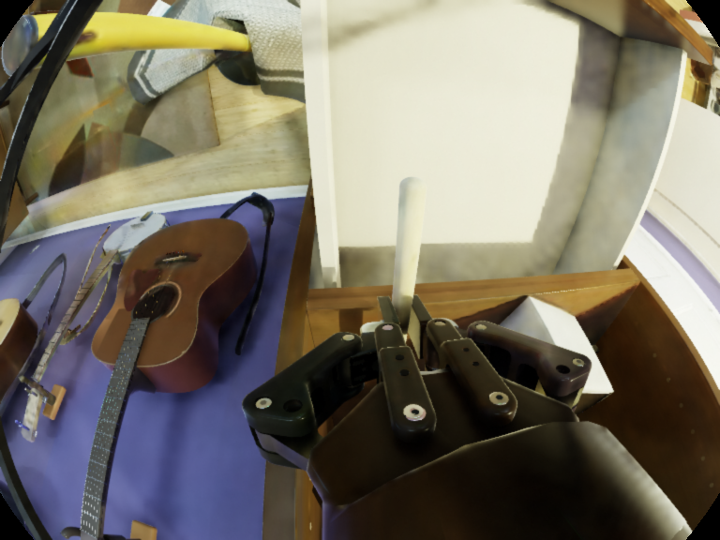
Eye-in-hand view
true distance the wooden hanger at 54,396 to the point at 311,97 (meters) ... 0.937
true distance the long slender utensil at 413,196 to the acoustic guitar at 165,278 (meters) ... 0.649
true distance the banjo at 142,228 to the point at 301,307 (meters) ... 1.054
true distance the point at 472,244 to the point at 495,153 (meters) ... 0.108
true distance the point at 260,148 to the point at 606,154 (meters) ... 1.222
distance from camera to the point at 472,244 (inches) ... 12.3
